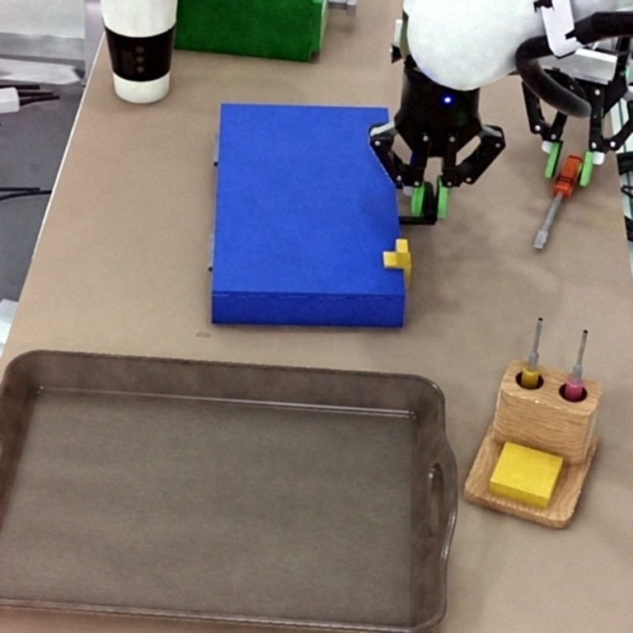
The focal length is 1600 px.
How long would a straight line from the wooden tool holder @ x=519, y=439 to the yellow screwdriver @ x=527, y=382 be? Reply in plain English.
The distance separating the wooden tool holder @ x=519, y=439 and the yellow screwdriver @ x=527, y=382 is roughly 0.05 meters.
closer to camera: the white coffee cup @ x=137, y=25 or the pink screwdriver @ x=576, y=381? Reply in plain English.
In this photo, of the white coffee cup @ x=137, y=25 and the pink screwdriver @ x=576, y=381, the one closer to the camera is the pink screwdriver.
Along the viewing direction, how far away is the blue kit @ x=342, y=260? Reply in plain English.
From the lens, the blue kit @ x=342, y=260 is about 1.52 meters away.
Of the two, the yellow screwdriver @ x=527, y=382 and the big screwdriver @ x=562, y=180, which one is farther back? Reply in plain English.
Depth comparison of the yellow screwdriver @ x=527, y=382 and the big screwdriver @ x=562, y=180: the farther is the big screwdriver.
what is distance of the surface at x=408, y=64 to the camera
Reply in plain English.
Seen from the camera, the surface at x=408, y=64 lies at a depth of 1.45 meters.
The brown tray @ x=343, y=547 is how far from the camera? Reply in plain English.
Looking through the camera, the brown tray @ x=343, y=547 is about 1.30 meters away.
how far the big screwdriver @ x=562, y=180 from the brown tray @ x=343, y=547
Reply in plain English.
Going straight from the big screwdriver @ x=562, y=180 to the brown tray @ x=343, y=547 covers 0.56 meters.
